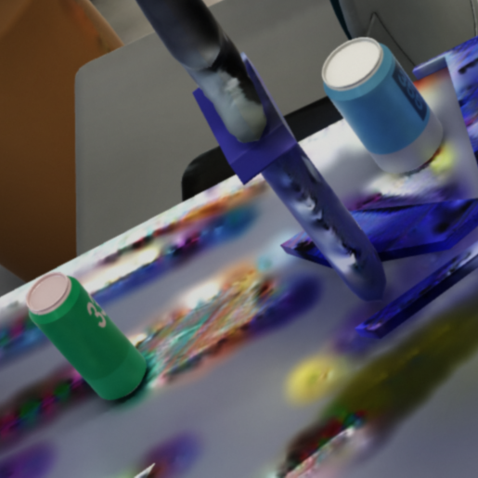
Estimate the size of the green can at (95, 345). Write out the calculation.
Physical span ≈ 14.8 cm
Edge pixels: (37, 280), (134, 389)
Span in pixels = √((134 − 37)² + (389 − 280)²) = 146 px
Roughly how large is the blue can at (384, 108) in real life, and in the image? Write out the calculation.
Physical span ≈ 14.4 cm
Edge pixels: (339, 46), (424, 163)
Span in pixels = √((424 − 339)² + (163 − 46)²) = 145 px
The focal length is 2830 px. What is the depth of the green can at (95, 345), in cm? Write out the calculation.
Depth = focal length × physical span ÷ span in pixels = 2830 × 14.8 ÷ 146 = 286.9 cm
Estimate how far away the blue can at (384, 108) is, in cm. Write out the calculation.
Depth = focal length × physical span ÷ span in pixels = 2830 × 14.4 ÷ 145 = 281.0 cm
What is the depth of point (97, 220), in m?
3.47
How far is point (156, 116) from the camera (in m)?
3.55
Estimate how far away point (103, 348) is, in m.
2.75
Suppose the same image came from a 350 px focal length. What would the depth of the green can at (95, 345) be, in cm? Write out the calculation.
Depth = focal length × physical span ÷ span in pixels = 350 × 14.8 ÷ 146 = 35.5 cm
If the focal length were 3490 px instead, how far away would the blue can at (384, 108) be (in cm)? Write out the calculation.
Depth = focal length × physical span ÷ span in pixels = 3490 × 14.4 ÷ 145 = 346.6 cm
